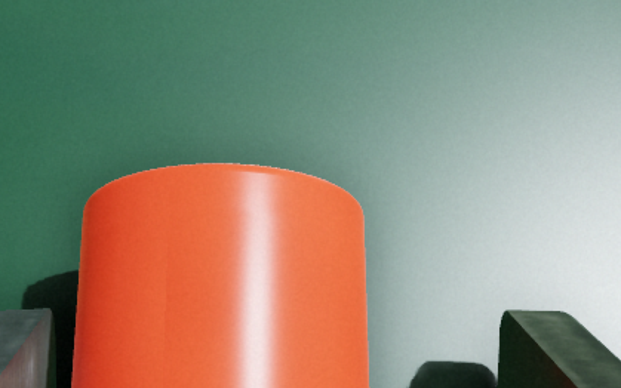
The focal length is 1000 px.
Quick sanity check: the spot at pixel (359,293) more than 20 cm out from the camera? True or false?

False.

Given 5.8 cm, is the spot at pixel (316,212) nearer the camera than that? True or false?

False.

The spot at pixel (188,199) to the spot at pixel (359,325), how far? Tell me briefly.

Roughly 2.0 cm.

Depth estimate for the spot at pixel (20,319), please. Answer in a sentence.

The spot at pixel (20,319) sits about 9.8 cm away.

